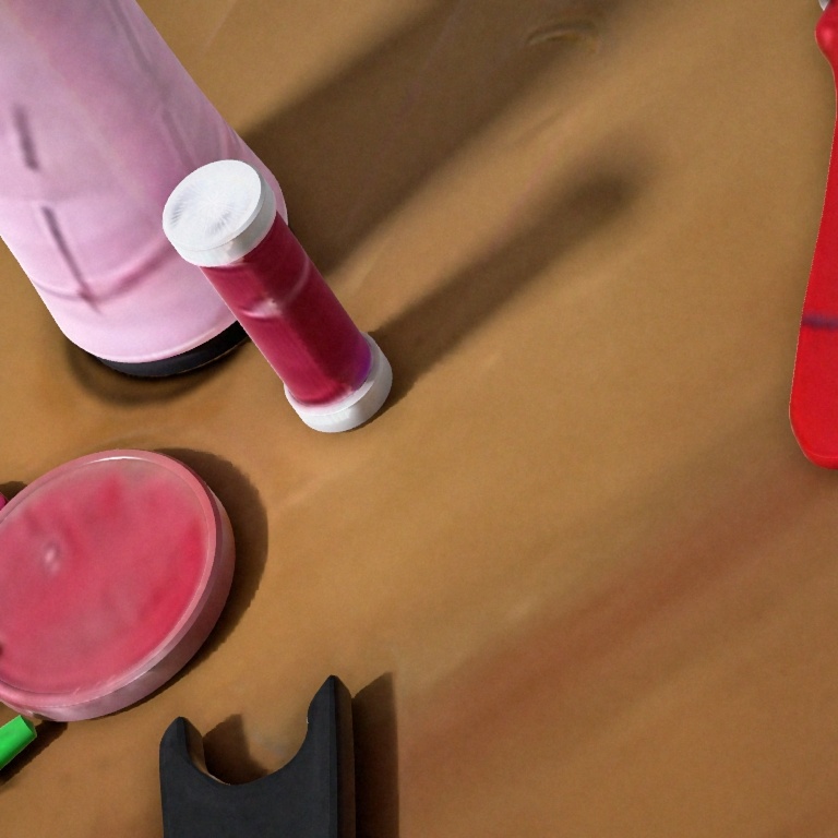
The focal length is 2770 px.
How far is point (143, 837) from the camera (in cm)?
48.6
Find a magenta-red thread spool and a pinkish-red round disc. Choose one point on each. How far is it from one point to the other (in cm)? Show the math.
Magenta-red thread spool: pixel (264, 262), depth ~ 48.4 cm
Pinkish-red round disc: pixel (97, 553), depth ~ 51.6 cm
Difference across the image ~ 6.2 cm
Depth difference = 51.6 - 48.4 = 3.2 cm
Straight-line distance = sqrt(difference across the image**2 + depth difference**2) = sqrt(6.2**2 + 3.2**2) = 7.0 cm
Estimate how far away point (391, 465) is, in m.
0.51
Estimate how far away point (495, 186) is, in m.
0.54
